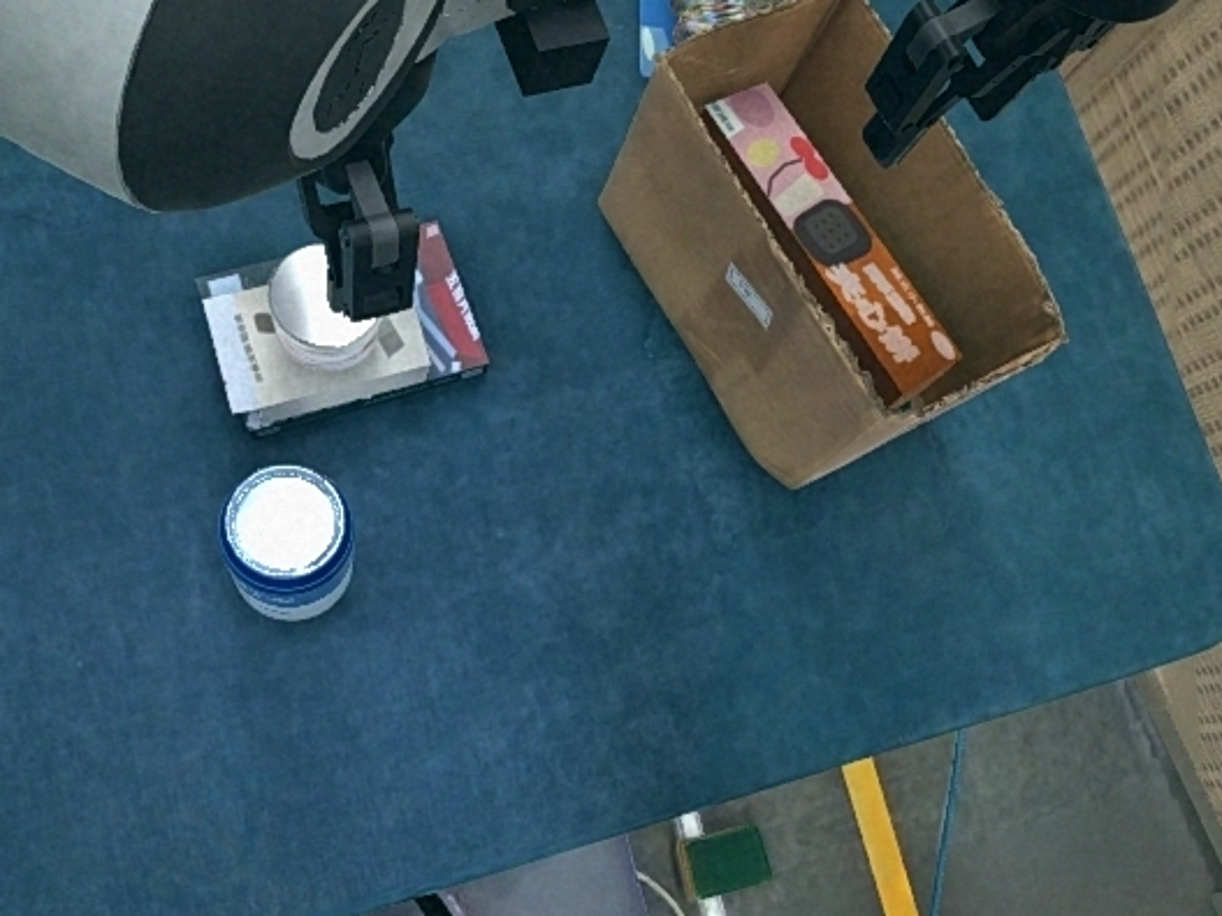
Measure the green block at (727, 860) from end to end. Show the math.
True size ≈ 10.2 cm
Opposite edges: (684, 872), (764, 850)
Size in the image = √((764 - 684)² + (872 - 850)²) = 83 px
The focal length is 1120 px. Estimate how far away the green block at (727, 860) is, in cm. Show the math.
Depth = focal length · true size / size in the image = 1120 · 10.2 / 83 = 137.6 cm
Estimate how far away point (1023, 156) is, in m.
0.806
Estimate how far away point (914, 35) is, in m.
0.419
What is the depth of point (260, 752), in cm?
60.1
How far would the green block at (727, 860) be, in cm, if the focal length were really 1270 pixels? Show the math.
Depth = focal length · true size / size in the image = 1270 · 10.2 / 83 = 156.1 cm
